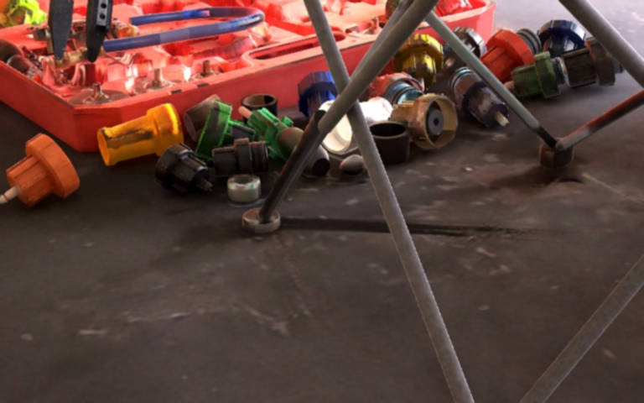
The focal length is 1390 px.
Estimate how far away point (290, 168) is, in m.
1.139
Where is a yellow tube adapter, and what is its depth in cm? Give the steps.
Position in the image: (153, 133)
Endpoints: (101, 153), (180, 122)
Span in pixels = √((180 − 101)² + (153 − 122)²) = 85 px
Real span ≈ 8.8 cm
Depth = focal length × real span ÷ span in pixels = 1390 × 8.8 ÷ 85 = 143.9 cm
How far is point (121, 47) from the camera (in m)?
1.525
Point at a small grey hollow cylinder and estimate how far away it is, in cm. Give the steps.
Position in the image: (244, 188)
Endpoints: (227, 187), (260, 187)
Span in pixels = 260 − 227 = 33 px
Real span ≈ 3.1 cm
Depth = focal length × real span ÷ span in pixels = 1390 × 3.1 ÷ 33 = 130.6 cm
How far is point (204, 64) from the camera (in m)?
1.519
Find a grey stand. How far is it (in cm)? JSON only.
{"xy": [408, 24], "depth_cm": 87.9}
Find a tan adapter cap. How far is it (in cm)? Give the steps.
Position in the image: (423, 112)
Endpoints: (409, 100), (451, 140)
Span in pixels = √((451 − 409)² + (140 − 100)²) = 58 px
Real span ≈ 6.0 cm
Depth = focal length × real span ÷ span in pixels = 1390 × 6.0 ÷ 58 = 143.8 cm
